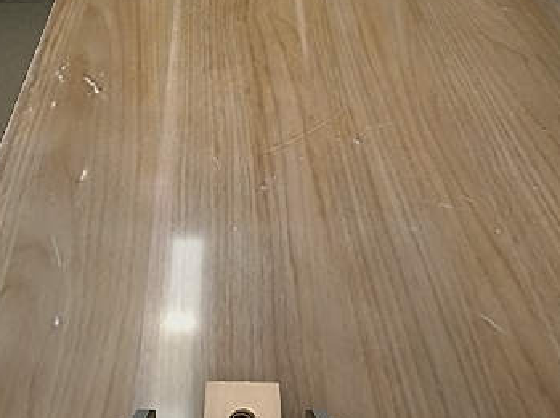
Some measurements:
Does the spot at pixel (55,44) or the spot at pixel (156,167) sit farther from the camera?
The spot at pixel (55,44), by depth.
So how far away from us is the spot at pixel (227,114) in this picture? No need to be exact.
Its depth is about 0.27 meters.
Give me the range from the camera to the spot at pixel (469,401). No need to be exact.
The camera is 0.20 meters from the spot at pixel (469,401).
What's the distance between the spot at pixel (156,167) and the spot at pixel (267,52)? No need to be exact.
Best guess: 0.14 meters.
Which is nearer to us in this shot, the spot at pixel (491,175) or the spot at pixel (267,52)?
The nearer one is the spot at pixel (491,175).
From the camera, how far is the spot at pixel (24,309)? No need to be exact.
Somewhere near 0.19 meters.
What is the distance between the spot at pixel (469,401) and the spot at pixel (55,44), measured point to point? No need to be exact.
They're about 0.36 meters apart.
